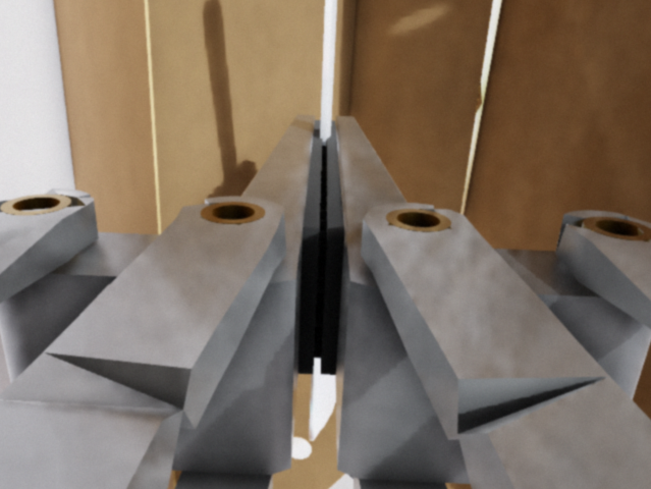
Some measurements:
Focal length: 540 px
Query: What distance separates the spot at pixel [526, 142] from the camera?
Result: The camera is 6.3 inches from the spot at pixel [526, 142].
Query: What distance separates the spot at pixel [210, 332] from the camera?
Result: The camera is 1.2 inches from the spot at pixel [210, 332].
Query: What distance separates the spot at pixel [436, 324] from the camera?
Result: The camera is 1.3 inches from the spot at pixel [436, 324].
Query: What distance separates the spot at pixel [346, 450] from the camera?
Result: The camera is 2.2 inches from the spot at pixel [346, 450].
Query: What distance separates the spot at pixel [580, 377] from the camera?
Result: The camera is 1.1 inches from the spot at pixel [580, 377].
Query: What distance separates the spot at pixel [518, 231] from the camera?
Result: The camera is 6.6 inches from the spot at pixel [518, 231].
